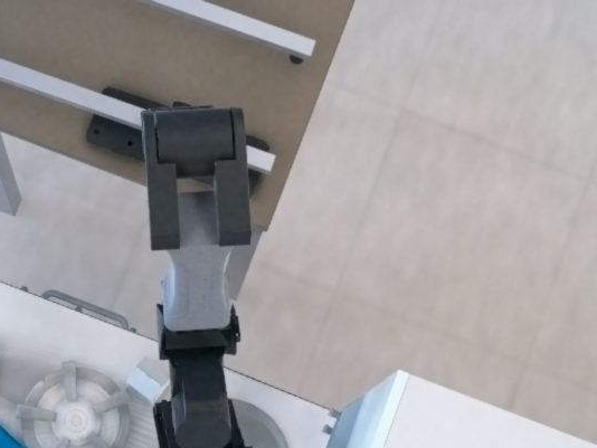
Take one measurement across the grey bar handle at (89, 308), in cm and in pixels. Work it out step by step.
Real size ≈ 11.5 cm
Edge pixels: (44, 291), (128, 323)
Size in pixels = √((128 - 44)² + (323 - 291)²) = 90 px
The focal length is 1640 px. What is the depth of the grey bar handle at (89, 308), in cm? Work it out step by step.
Depth = focal length · real size / size in pixels = 1640 · 11.5 / 90 = 209.6 cm
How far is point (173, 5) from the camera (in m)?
1.841
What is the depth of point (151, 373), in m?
1.893
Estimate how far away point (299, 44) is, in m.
1.844
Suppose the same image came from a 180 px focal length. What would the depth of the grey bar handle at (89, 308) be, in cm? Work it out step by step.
Depth = focal length · real size / size in pixels = 180 · 11.5 / 90 = 23.0 cm
